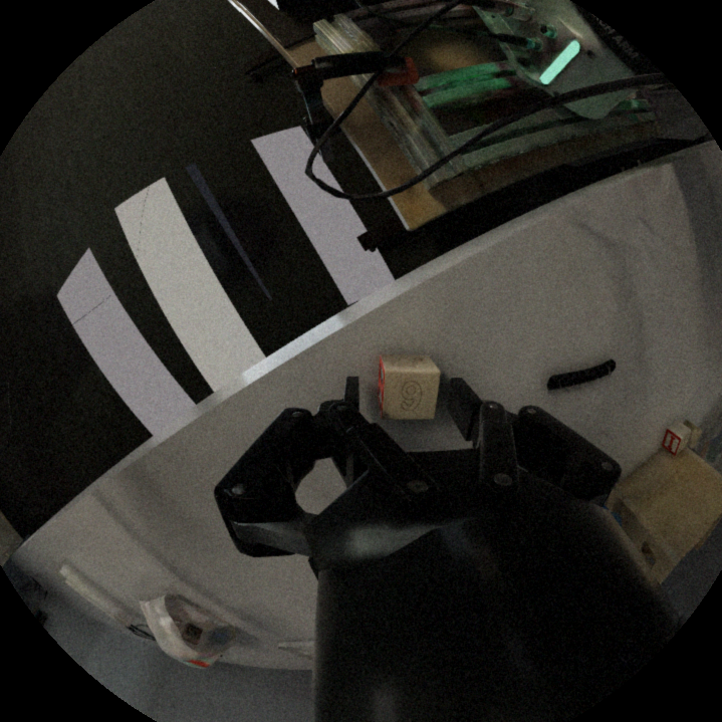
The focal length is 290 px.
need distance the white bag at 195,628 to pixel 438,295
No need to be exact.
0.64 m
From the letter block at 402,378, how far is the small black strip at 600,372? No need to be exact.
0.17 m
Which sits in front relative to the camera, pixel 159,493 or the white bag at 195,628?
pixel 159,493
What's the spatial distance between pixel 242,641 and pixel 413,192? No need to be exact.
0.87 m
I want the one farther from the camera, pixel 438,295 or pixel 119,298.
pixel 119,298
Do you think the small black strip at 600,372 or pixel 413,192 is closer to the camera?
the small black strip at 600,372
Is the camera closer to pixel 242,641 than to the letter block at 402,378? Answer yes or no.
no
